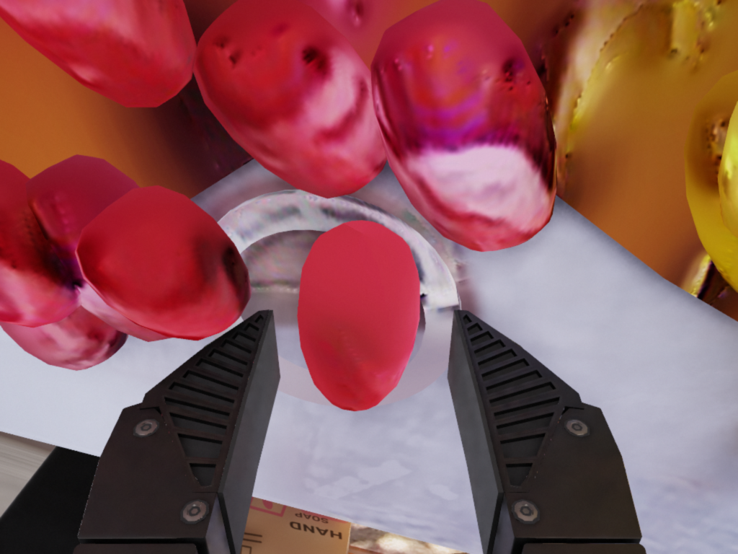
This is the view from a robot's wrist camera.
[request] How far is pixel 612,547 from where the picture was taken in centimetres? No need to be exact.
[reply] 10 cm
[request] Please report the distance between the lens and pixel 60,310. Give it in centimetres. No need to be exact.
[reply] 16 cm
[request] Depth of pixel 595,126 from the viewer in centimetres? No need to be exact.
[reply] 13 cm
